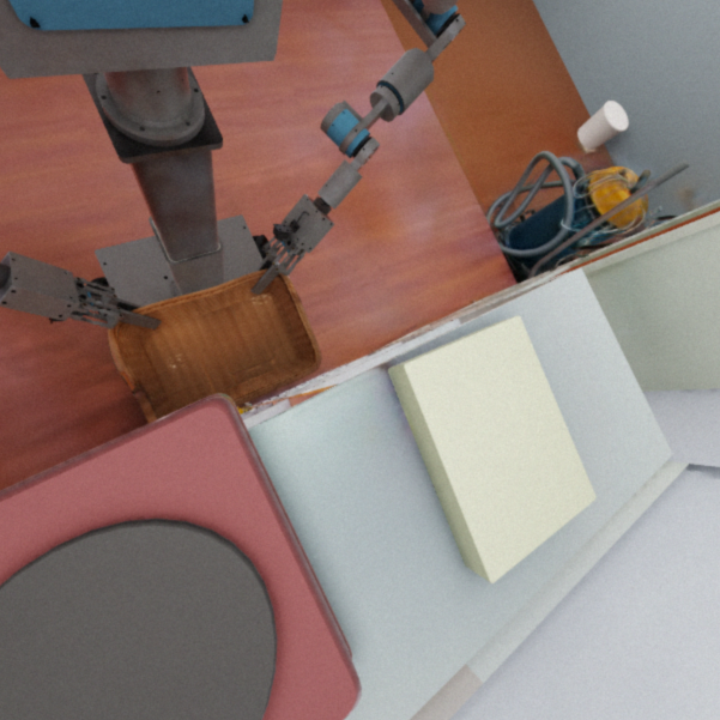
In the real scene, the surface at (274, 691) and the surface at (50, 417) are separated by 174.2 cm, point to point.
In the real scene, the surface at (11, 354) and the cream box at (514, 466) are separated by 193.7 cm, point to point.
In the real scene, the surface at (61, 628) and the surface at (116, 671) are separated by 4.1 cm, point to point.
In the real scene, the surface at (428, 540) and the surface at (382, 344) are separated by 169.2 cm, point to point.
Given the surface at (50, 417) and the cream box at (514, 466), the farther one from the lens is the surface at (50, 417).
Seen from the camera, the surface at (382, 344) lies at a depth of 205.8 cm.
